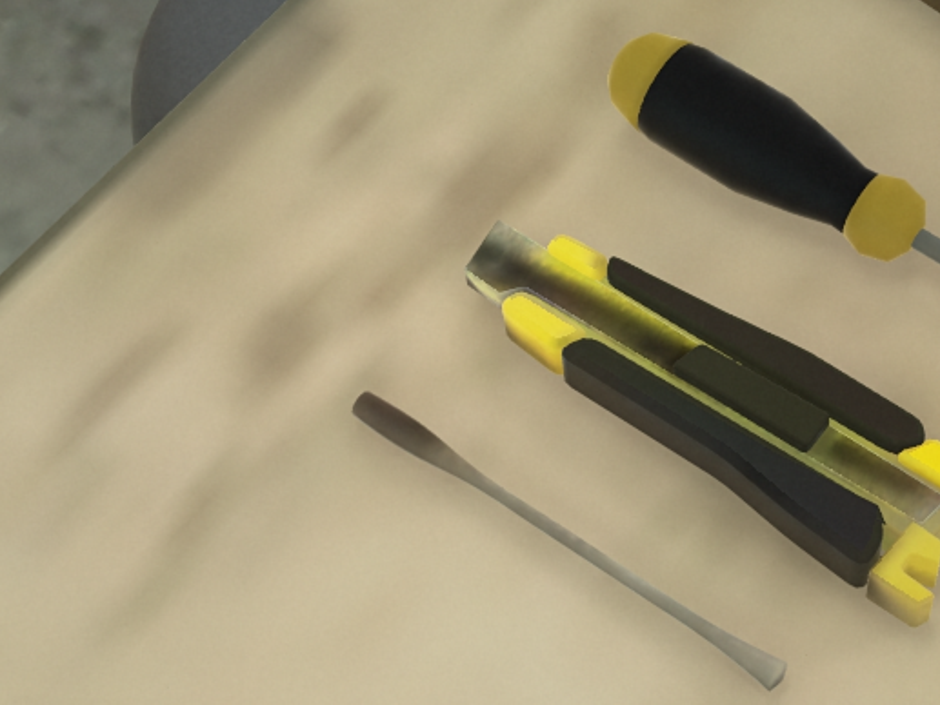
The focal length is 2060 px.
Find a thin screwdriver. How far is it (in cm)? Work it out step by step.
Pixel: (419, 440)
Edges: (356, 399), (781, 679)
Size in the image = sqrt((781 - 356)**2 + (679 - 399)**2) = 509 px
Real size ~ 12.2 cm
Depth = focal length * real size / size in the image = 2060 * 12.2 / 509 = 49.4 cm
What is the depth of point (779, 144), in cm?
51.2
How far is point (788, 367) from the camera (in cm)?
48.7
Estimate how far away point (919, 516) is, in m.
0.466
